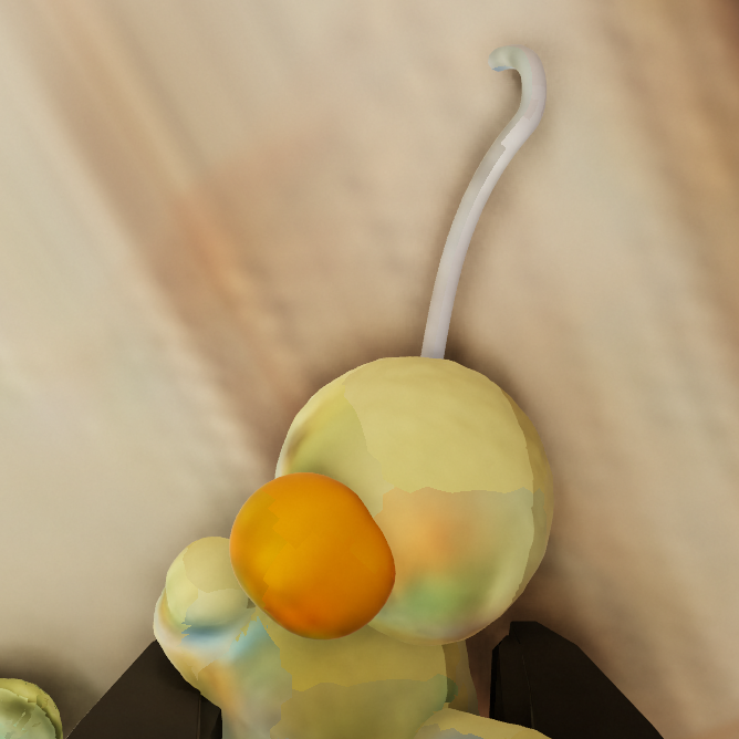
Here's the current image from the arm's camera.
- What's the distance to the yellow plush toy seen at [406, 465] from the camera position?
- 100 mm.
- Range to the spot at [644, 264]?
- 128 mm.
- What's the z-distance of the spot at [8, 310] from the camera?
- 130 mm.
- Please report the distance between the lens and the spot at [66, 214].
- 126 mm.
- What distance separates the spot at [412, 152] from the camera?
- 123 mm.
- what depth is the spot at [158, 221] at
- 126 mm.
